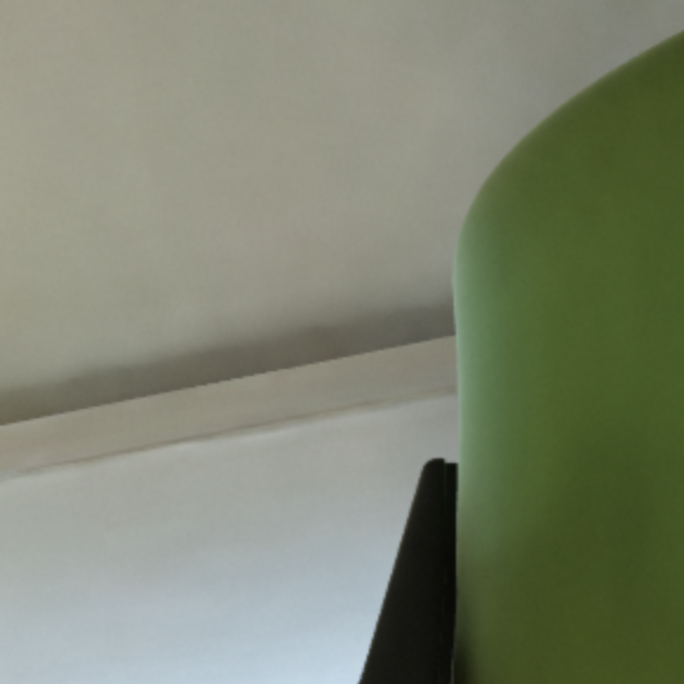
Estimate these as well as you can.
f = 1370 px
How far is the point at (605, 212) from where the picture was taken? Reply in plain English. It's roughly 9.0 cm from the lens.
Need the camera-distance difference: the point at (367, 210) minus the point at (389, 668). Reply in plain English. Around 42.0 cm, I think.
How long would a straight line from the point at (480, 52) to the point at (12, 419) be? Reply in plain English. Looks like 24.0 cm.
how far apart the point at (128, 358) and the point at (367, 210)
Reply in plain English. Best guess: 11.5 cm.
does the point at (480, 52) sit further than 70 cm away from the lens nope
Checking: how far is the point at (128, 358) from my camera right now? Reply in plain English. 55.3 cm from the camera.
Looking at this photo, what's the depth of the point at (12, 419)? Reply in plain English. Roughly 56.7 cm.
